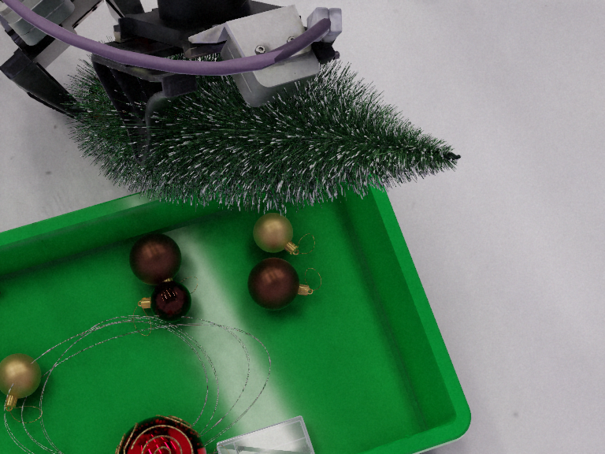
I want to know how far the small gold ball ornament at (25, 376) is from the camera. Approximately 903 mm.
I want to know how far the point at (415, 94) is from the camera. Approximately 1042 mm.
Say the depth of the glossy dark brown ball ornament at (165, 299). Approximately 928 mm.
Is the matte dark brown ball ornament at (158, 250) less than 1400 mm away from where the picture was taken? Yes.
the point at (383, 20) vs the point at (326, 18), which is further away The point at (383, 20).
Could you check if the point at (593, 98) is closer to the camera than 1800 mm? Yes.
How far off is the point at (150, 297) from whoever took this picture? Approximately 940 mm.
